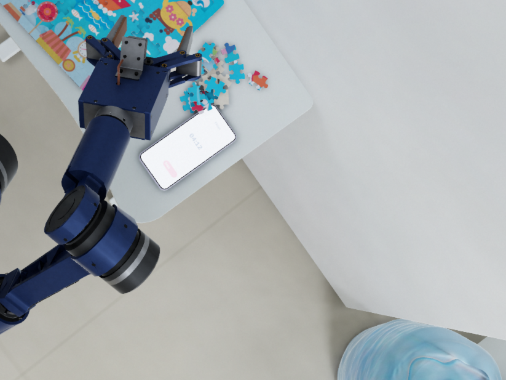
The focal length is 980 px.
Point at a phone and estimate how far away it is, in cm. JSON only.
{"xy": [173, 160], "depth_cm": 175.2}
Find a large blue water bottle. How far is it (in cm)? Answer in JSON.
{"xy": [391, 373], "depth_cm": 224.1}
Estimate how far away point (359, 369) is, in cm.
235.9
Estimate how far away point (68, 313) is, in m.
2.483
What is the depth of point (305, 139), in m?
1.995
